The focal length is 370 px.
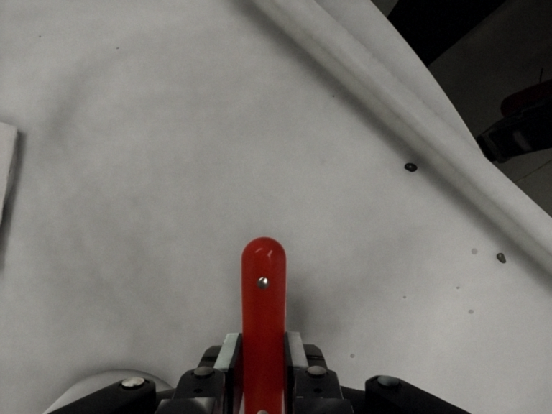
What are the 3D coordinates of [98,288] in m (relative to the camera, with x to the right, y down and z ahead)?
(-0.092, 0.043, 0.195)

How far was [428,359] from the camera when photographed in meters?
0.201

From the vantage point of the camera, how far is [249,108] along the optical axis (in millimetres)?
195

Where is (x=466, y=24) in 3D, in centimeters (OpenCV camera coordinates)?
(16.6, -16.0, 32.7)

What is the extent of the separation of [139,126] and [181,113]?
0.075 feet

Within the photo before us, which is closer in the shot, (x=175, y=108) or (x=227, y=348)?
(x=227, y=348)

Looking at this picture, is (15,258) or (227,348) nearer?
(227,348)

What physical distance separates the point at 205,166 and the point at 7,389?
15.6 cm

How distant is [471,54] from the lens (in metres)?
0.932

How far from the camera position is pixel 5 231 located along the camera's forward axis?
193 millimetres

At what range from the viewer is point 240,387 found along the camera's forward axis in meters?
0.126

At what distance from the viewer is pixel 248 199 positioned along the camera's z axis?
0.196 m

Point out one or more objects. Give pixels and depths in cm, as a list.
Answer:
- red handled knife [264,271]: 13.8 cm

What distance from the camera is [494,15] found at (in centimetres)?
93.2

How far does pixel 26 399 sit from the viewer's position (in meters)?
0.195

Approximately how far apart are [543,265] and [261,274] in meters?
0.154

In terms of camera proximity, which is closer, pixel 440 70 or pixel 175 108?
pixel 175 108

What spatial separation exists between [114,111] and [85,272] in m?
0.085
